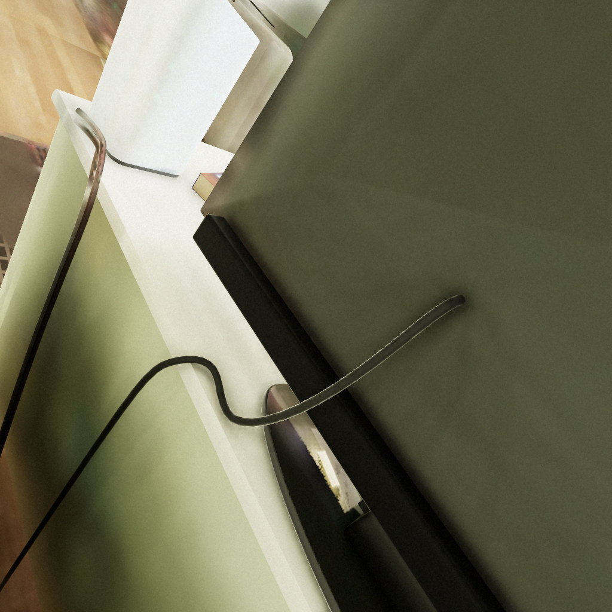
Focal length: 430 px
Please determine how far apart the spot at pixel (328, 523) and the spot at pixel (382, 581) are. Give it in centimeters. 4.9 centimeters
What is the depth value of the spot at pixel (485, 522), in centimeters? 25.6 centimeters
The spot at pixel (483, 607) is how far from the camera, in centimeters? 24.6 centimeters
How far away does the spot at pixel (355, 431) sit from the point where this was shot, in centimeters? 29.2 centimeters
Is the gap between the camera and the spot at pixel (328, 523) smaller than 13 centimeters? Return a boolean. False
